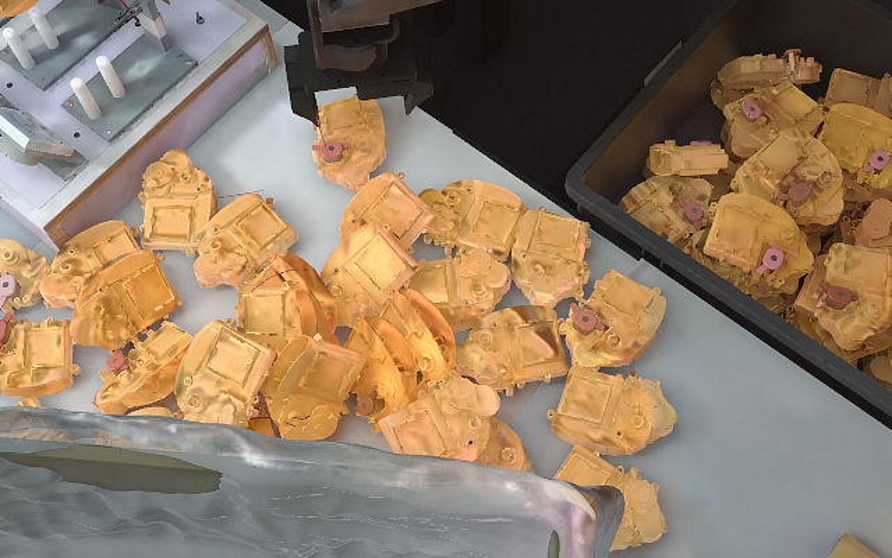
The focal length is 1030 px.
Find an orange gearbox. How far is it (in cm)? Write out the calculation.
Pixel: (354, 129)
Edges: (313, 144), (385, 141)
Apparent size = √((385 - 313)² + (144 - 141)²) = 72 px
Physical size ≈ 7.7 cm
Depth = focal length × physical size / apparent size = 1030 × 7.7 / 72 = 110.2 cm
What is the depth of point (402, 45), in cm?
94.7
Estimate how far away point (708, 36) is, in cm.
110.8
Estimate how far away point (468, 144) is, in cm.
107.9
